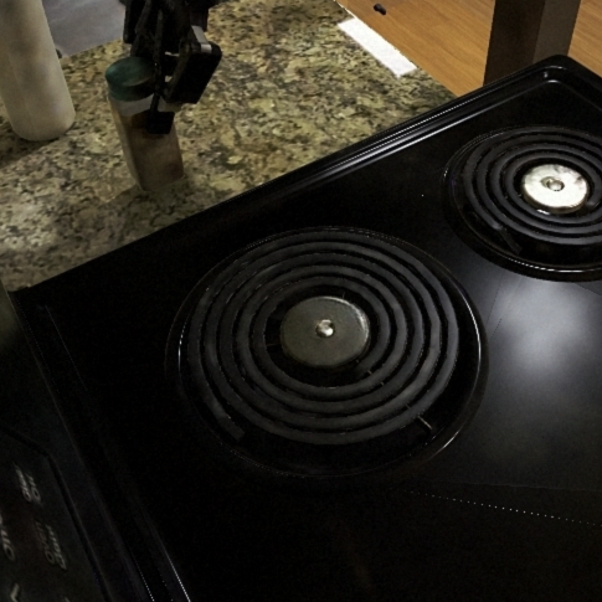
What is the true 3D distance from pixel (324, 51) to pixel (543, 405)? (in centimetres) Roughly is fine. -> 54 centimeters.
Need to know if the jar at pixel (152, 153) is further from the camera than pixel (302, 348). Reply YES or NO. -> YES.
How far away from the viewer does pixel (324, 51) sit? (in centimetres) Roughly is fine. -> 86 centimeters.
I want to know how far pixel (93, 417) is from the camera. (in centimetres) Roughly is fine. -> 50 centimeters.
